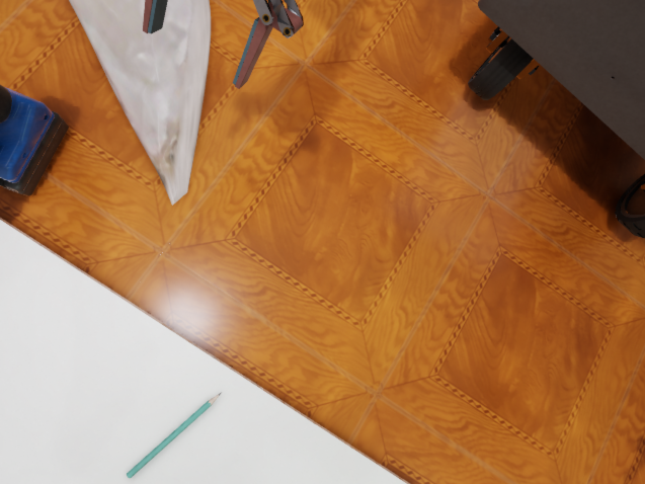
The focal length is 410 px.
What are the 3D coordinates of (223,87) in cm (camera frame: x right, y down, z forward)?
(-16.6, -25.9, 69.0)

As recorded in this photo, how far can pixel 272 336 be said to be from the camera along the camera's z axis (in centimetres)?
64.7

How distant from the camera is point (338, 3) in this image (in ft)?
2.468

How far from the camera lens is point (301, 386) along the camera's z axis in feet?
2.115

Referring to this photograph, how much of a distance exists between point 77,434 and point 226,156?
0.455 meters

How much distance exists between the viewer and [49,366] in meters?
0.568

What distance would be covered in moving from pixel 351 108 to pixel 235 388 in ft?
1.640

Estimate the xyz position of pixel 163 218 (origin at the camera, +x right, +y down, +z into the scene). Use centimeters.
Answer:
(-24.8, -3.7, 64.3)

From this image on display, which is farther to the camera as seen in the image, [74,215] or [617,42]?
[74,215]

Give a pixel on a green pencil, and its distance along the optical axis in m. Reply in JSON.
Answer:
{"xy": [183, 426], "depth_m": 0.580}

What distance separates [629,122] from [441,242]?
1.014ft

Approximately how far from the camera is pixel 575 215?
2.558ft

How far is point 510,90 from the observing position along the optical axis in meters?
0.793

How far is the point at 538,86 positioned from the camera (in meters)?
0.806

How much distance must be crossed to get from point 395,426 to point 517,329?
27.5cm

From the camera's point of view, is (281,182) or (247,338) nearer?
(247,338)

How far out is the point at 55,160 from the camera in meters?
0.626

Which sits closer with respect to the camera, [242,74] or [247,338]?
[242,74]
